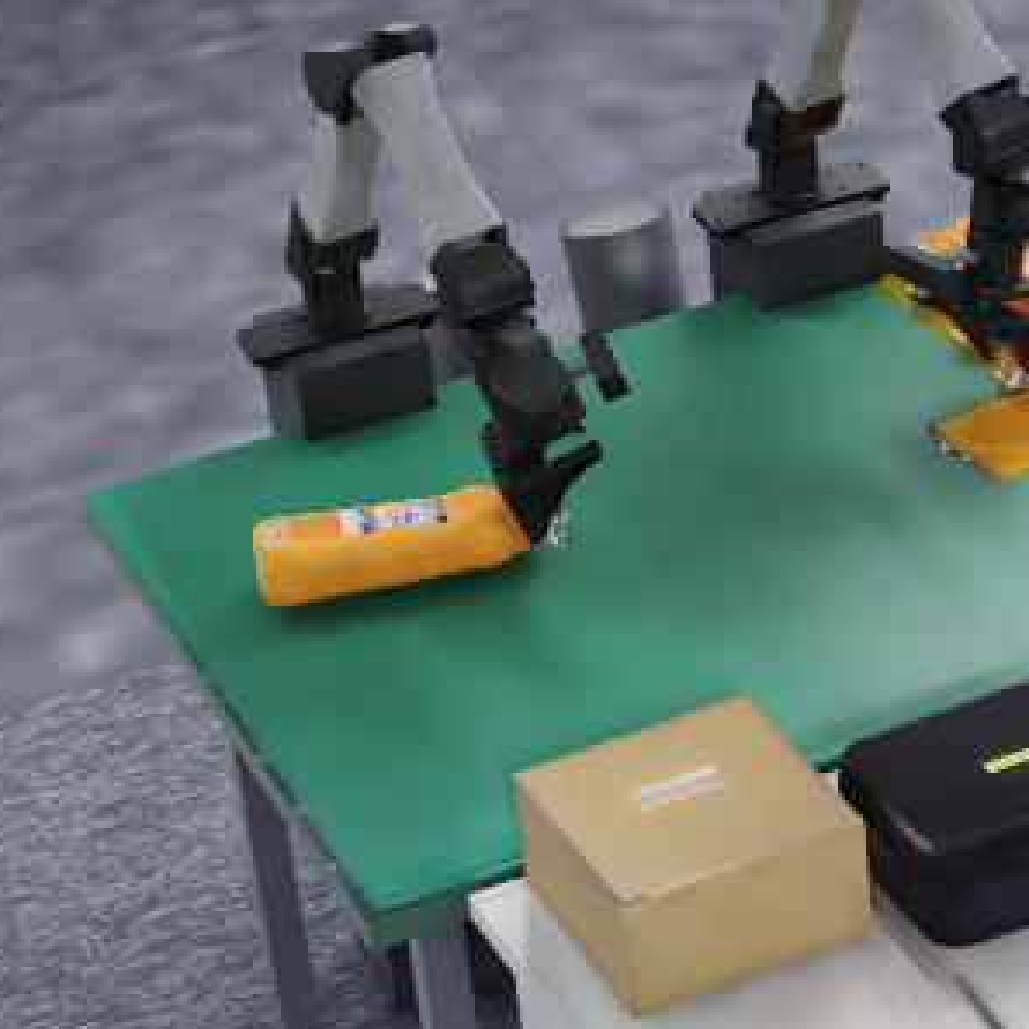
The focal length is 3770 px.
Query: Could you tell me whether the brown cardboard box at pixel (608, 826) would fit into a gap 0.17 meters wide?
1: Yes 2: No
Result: 2: No
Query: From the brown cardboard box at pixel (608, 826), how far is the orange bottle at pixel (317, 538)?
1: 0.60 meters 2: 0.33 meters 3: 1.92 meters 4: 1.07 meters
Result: 1: 0.60 meters
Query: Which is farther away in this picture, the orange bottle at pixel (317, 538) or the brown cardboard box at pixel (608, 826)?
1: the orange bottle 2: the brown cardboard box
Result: 1: the orange bottle
